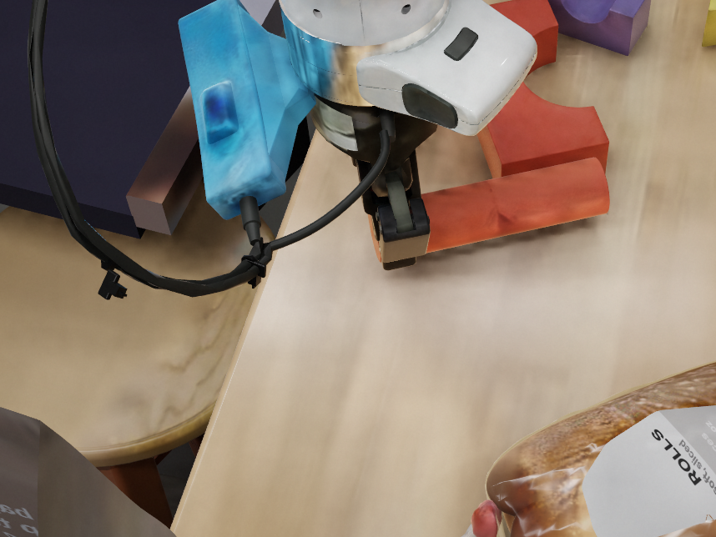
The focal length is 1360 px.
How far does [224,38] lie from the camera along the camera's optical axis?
74.4 cm

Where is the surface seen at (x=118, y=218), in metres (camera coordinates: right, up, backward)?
(-0.191, 0.040, -1.091)

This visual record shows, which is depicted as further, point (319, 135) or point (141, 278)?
point (319, 135)

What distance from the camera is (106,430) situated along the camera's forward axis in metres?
1.191

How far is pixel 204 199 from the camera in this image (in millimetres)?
1341

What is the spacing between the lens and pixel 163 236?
1.317m

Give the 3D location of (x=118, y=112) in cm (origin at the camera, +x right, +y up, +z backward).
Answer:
(-20.1, 13.1, -114.9)

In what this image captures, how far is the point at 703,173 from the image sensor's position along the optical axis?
924mm

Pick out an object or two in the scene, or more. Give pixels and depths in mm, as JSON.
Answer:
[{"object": "long red block", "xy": [531, 208], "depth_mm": 859}, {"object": "purple arch block", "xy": [587, 19], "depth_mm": 992}]

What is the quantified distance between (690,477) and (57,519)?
36.7 cm

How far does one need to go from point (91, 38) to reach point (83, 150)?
13.2cm

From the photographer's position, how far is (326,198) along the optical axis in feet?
3.060

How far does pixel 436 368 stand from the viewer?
0.846 meters

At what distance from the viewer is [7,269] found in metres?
1.307

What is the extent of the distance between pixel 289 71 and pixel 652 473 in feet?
0.928

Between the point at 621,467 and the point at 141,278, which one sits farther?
the point at 621,467

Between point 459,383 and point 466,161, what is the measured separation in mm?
181
